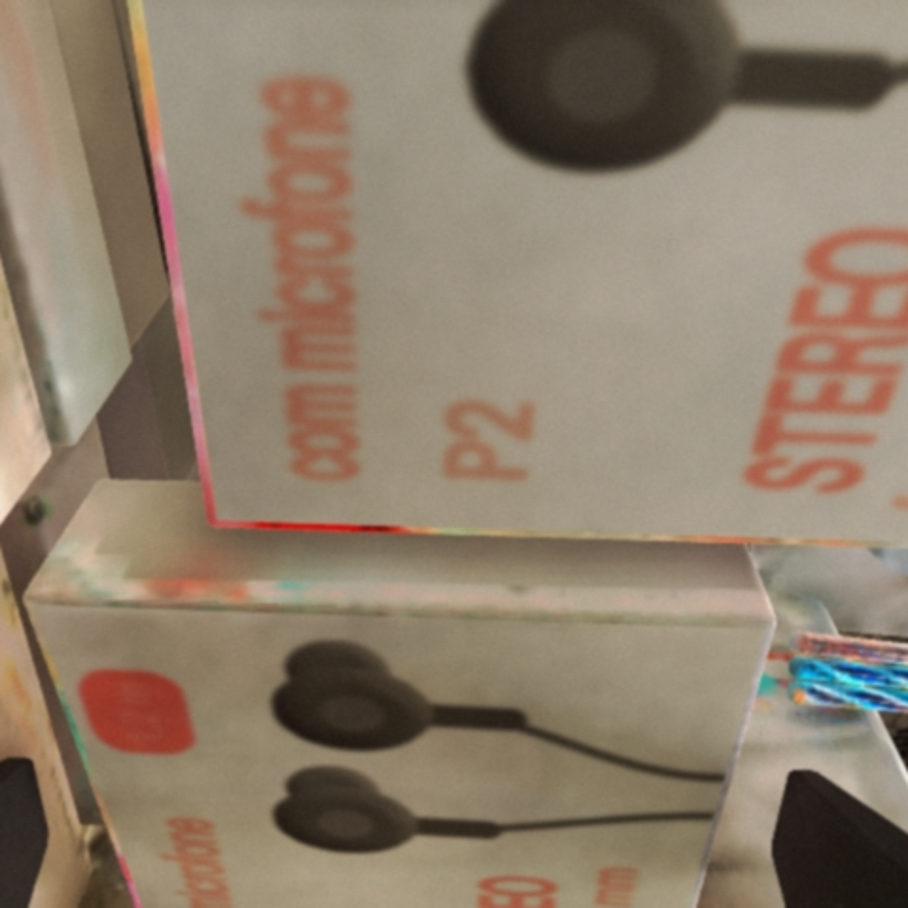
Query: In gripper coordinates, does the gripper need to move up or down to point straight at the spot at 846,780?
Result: Move the gripper down.
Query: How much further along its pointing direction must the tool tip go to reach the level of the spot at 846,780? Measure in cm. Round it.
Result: 4 cm ahead.
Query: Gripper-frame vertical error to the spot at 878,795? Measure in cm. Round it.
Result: Shift 3 cm down.
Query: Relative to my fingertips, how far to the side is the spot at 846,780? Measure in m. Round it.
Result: 0.08 m right, more or less.
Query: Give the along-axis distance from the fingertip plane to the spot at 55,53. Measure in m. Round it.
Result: The spot at 55,53: 0.03 m.
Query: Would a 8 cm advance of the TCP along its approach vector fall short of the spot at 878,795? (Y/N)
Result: N
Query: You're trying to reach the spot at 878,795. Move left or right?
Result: From what I can see, right.
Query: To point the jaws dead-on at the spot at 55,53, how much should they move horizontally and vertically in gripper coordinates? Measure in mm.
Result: You'd move 41 mm left and 85 mm up.
